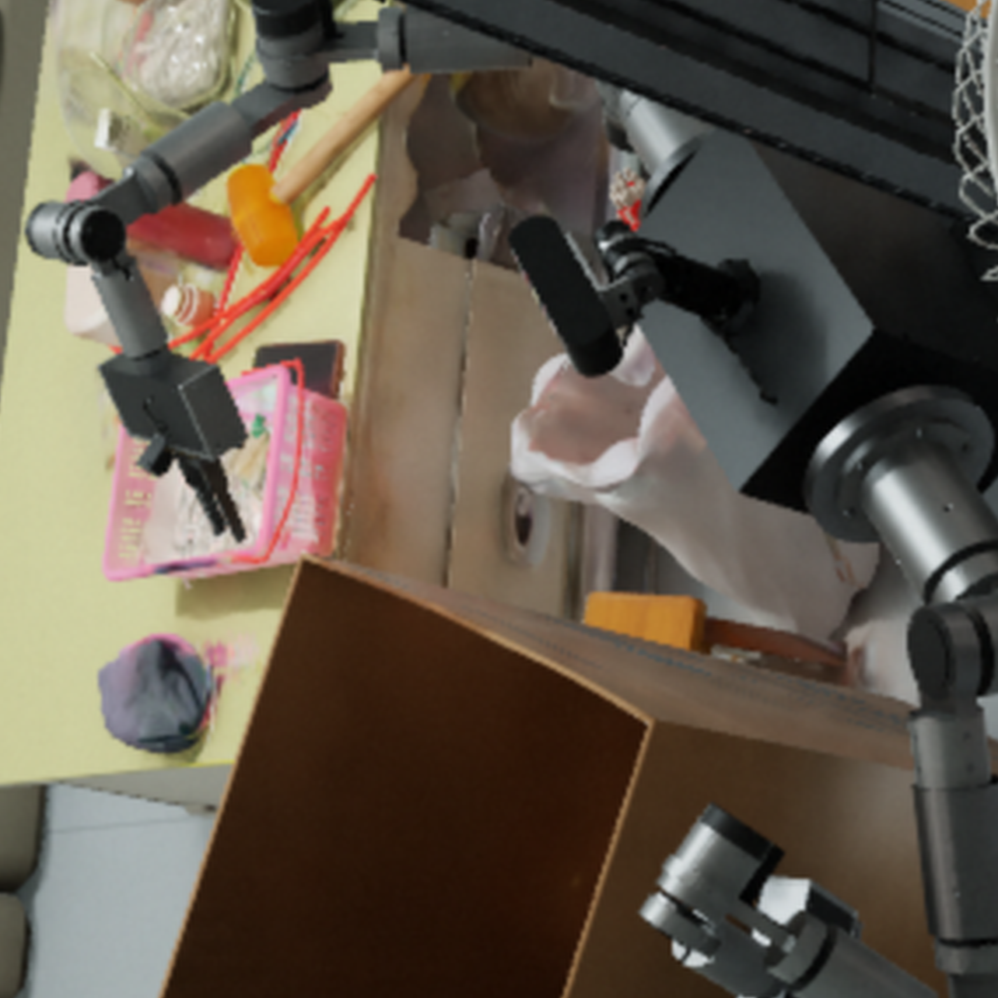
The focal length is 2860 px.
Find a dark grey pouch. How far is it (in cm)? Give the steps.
Pixel: (166, 705)
Edges: (155, 634), (155, 752)
Size in the image = 752 - 634 = 118 px
Actual size ≈ 13.5 cm
Depth = focal length · actual size / size in the image = 2860 · 13.5 / 118 = 327.2 cm
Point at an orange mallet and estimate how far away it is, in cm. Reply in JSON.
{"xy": [246, 204], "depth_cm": 329.5}
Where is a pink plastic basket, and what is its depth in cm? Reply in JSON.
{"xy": [309, 428], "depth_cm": 310.5}
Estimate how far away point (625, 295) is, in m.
2.25
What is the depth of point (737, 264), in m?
2.34
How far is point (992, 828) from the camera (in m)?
2.10
